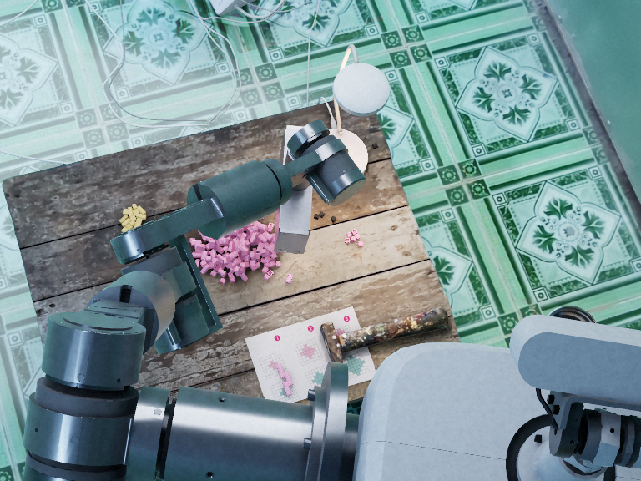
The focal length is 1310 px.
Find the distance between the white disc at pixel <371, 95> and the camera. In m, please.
about 1.80 m
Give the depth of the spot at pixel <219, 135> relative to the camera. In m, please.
about 2.13 m
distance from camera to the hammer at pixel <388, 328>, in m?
about 2.01 m
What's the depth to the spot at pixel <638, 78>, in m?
about 2.36 m
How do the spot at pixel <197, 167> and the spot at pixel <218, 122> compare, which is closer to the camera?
the spot at pixel <197, 167>
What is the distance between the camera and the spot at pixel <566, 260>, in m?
about 2.43 m
